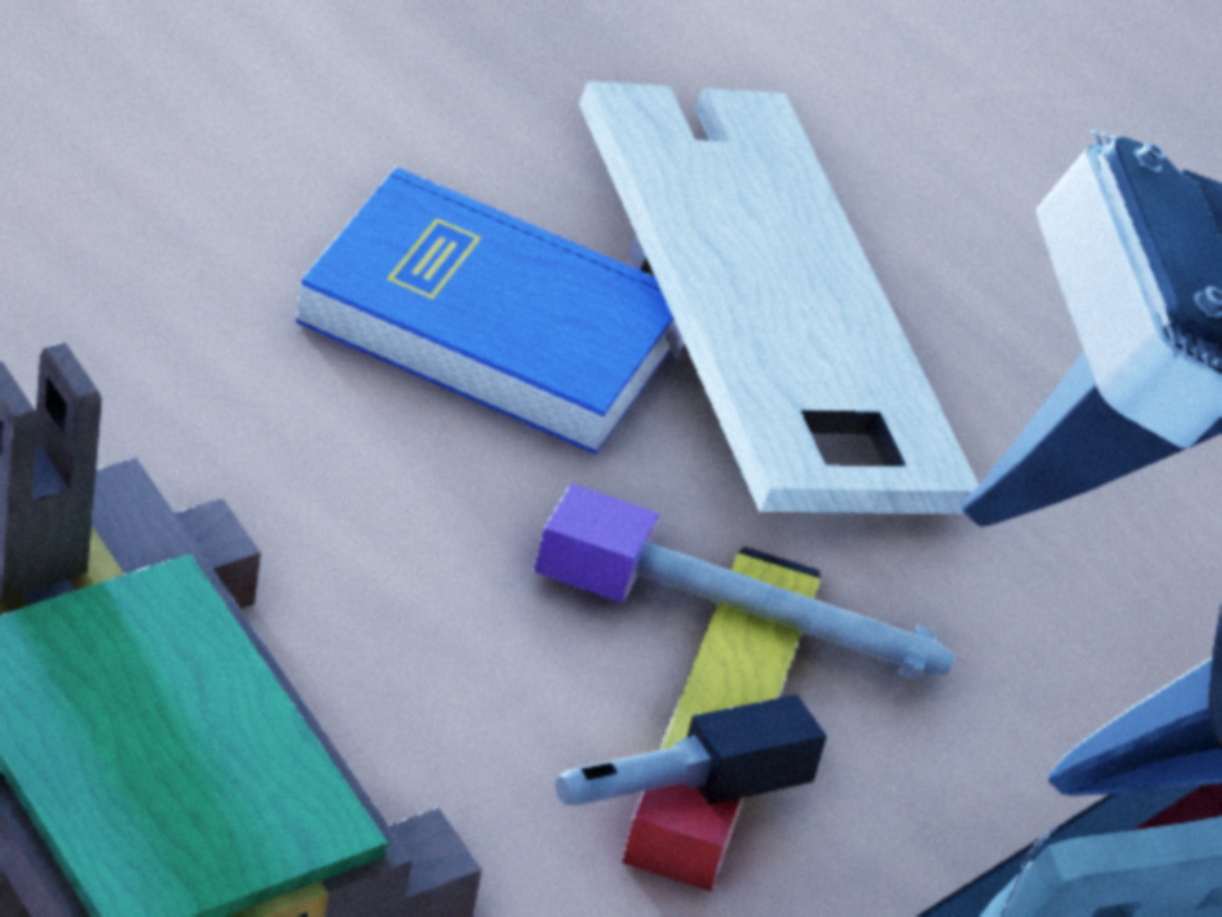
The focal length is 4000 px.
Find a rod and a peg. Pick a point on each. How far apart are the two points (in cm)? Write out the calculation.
Rod: pixel (613, 543), depth ≈ 116.1 cm
Peg: pixel (728, 744), depth ≈ 109.5 cm
Gap in the image plane ≈ 6.2 cm
Depth gap = 116.1 - 109.5 = 6.6 cm
Total distance = sqrt(gap in the image plane^2 + depth gap^2) = sqrt(6.2^2 + 6.6^2) = 9.1 cm
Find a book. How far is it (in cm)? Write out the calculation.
Position in the image: (495, 304)
Edge pixels: (336, 238), (650, 376)
Size in the image = sqrt((650 - 336)^2 + (376 - 238)^2) = 343 px
Physical size ≈ 10.7 cm
Depth = focal length * physical size / size in the image = 4000 * 10.7 / 343 = 124.8 cm
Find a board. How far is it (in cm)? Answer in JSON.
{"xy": [760, 279], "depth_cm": 124.5}
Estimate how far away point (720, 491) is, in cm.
121.3
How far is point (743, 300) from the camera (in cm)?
123.5
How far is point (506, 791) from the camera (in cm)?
111.7
